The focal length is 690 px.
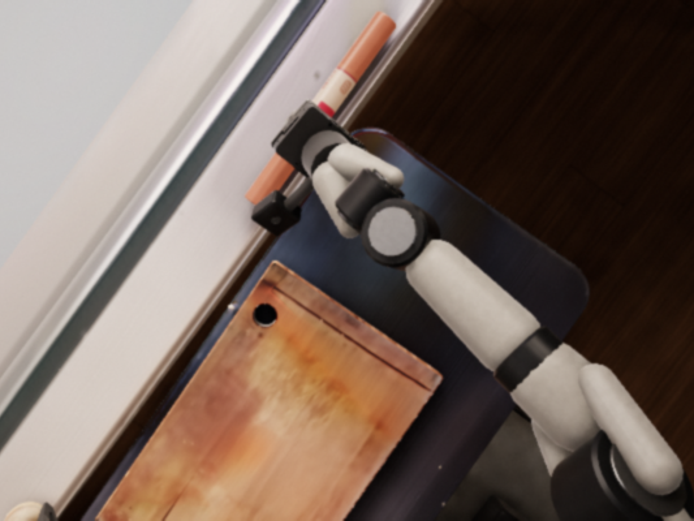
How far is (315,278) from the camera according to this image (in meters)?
0.883

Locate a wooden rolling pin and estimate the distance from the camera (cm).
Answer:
[362, 47], 84.1 cm

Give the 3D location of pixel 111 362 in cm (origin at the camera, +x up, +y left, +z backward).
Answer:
(-13.1, 30.3, -87.6)

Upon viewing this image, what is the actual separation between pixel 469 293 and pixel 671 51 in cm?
127.7

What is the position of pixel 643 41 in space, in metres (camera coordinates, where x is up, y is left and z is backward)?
(0.498, -0.673, -1.589)

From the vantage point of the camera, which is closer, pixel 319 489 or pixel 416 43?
pixel 319 489

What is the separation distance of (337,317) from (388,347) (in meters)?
0.075

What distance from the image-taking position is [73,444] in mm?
877

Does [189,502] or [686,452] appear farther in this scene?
[686,452]

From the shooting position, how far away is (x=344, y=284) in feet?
2.907

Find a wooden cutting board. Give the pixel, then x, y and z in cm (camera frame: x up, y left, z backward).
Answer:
[300, 440], at (-22.8, 5.9, -87.1)

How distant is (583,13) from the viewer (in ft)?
5.176

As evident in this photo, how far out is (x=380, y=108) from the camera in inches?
61.51

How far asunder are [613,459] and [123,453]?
1305mm

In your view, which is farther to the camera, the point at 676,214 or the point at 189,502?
the point at 676,214

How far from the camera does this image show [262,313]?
0.882 m

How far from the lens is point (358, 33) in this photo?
877 mm

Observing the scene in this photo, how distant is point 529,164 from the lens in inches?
62.57

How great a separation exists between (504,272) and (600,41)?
3.063 ft
